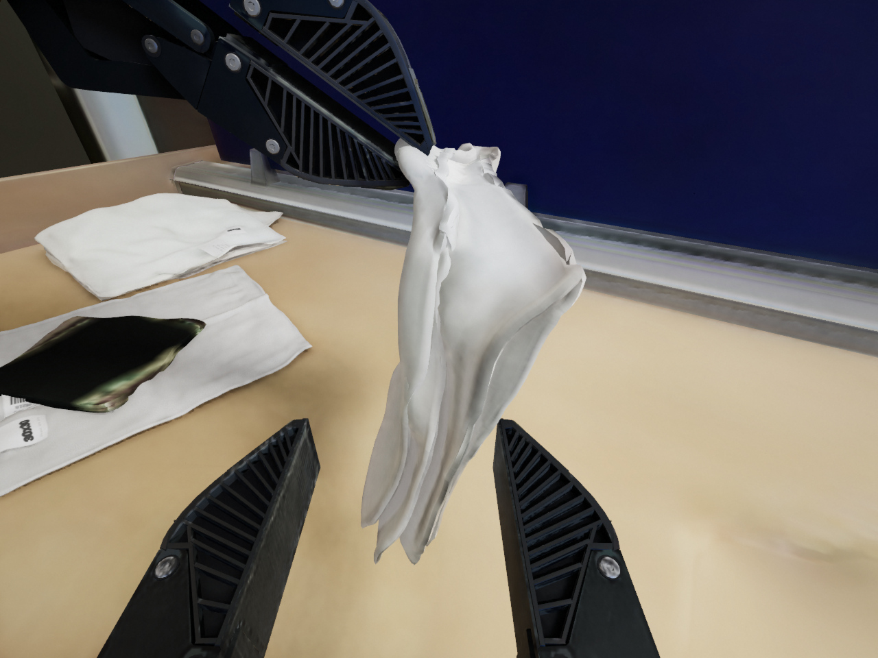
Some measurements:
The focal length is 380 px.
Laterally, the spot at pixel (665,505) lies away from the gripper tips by 0.18 metres to the right.
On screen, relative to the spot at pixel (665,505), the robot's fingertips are higher.
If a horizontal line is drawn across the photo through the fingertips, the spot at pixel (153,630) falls below it.
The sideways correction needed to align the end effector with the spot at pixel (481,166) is 0.02 metres to the right.
